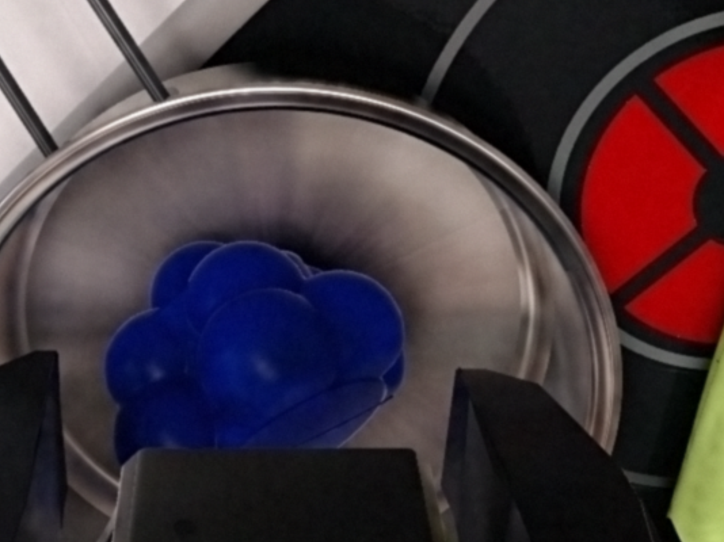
Question: Measure the spot at column 490, row 152 to the blue bumpy ball at column 210, row 328, straight line. Answer in meters.
Answer: 0.044 m

Question: Measure the spot at column 339, row 56 to the spot at column 71, row 247, straight line. Answer in meters.
Answer: 0.052 m

Question: Measure the spot at column 322, row 189 to the spot at column 511, row 10, straight line. Answer in meters.
Answer: 0.039 m

Question: Measure the spot at column 393, row 358 to the spot at column 534, row 164, straight line. Answer in meters.
Answer: 0.042 m

